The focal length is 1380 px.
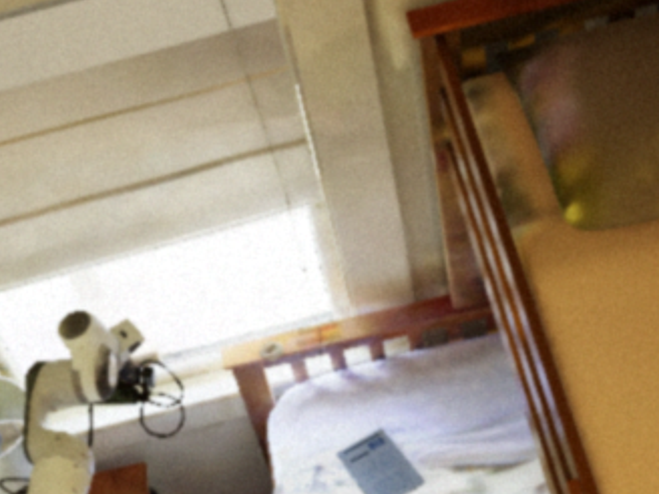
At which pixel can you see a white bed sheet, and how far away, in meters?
(467, 376), 3.319 meters

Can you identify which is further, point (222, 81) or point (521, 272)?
point (222, 81)

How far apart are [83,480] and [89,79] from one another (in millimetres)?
772

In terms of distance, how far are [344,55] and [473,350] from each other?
36.41 inches

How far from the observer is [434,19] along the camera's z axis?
8.597ft

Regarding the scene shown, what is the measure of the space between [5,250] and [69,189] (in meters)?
0.222

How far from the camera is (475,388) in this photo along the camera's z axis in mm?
3295

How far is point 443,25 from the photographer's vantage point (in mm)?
2607

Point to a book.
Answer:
(366,466)

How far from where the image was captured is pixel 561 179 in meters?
2.410

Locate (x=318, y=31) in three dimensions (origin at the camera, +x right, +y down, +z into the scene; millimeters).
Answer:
(-22, -420, 2708)

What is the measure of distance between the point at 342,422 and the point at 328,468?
0.521 ft

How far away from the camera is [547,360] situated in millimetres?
2139

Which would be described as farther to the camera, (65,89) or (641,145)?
(65,89)

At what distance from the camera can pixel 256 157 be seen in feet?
9.688

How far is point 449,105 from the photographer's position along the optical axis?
2.714 metres

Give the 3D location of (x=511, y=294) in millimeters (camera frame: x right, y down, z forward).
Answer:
(316, 82, 2408)

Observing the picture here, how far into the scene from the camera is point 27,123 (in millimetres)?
2730
